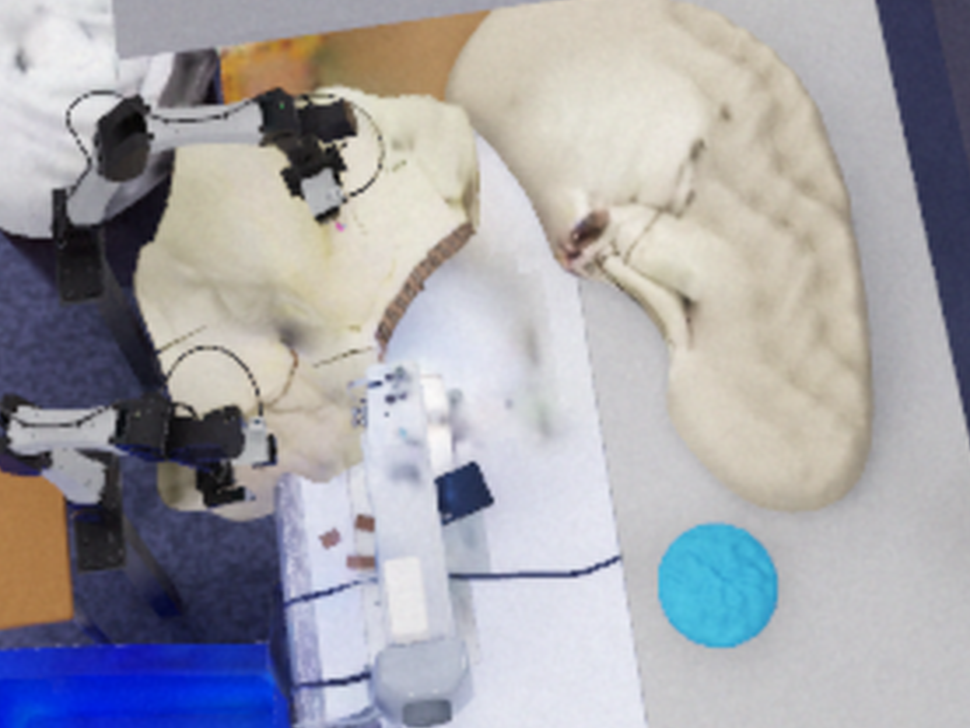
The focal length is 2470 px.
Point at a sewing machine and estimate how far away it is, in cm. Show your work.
Position in the image: (407, 421)
Opposite edges: (394, 364), (426, 699)
Size in the image = sqrt((426 - 394)**2 + (699 - 364)**2) = 337 px
Real size ~ 51.6 cm
Distance from the camera = focal length * real size / size in the image = 2470 * 51.6 / 337 = 378.2 cm
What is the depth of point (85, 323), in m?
4.901
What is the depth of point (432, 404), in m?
4.025
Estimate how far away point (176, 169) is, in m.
4.185
